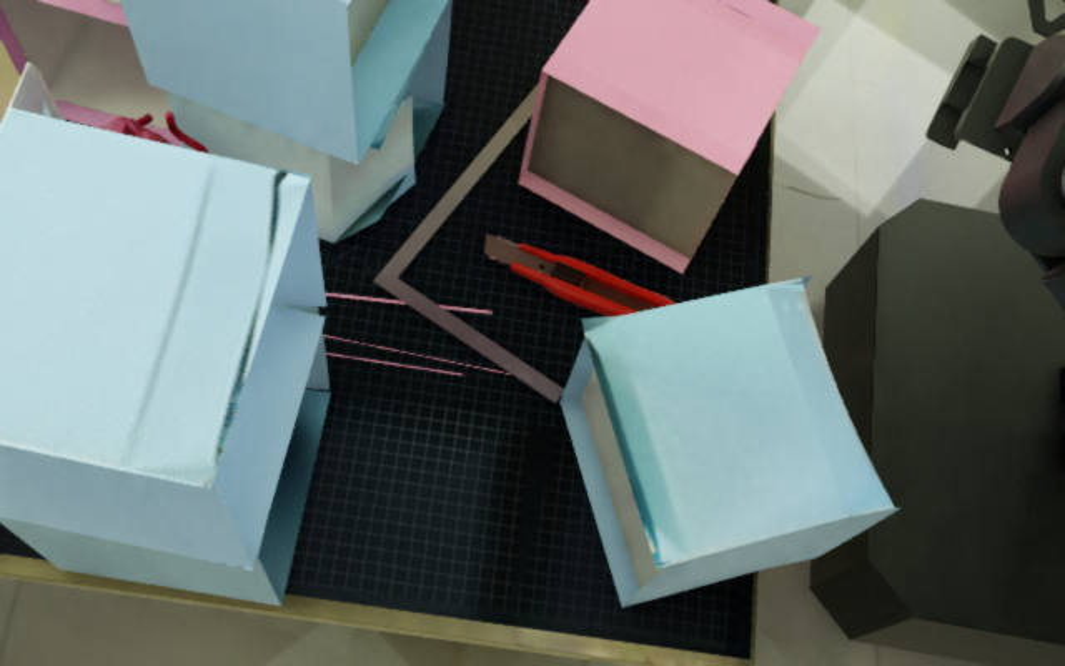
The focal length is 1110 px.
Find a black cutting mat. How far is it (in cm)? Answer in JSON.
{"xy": [510, 515], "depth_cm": 80.0}
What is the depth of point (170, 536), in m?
0.569
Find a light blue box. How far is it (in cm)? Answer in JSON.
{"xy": [664, 398], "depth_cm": 68.0}
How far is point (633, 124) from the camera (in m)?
0.789
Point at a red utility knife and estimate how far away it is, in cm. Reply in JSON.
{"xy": [593, 280], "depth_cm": 87.1}
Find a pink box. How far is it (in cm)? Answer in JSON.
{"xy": [651, 155], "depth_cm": 80.9}
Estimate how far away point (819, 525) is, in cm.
66.1
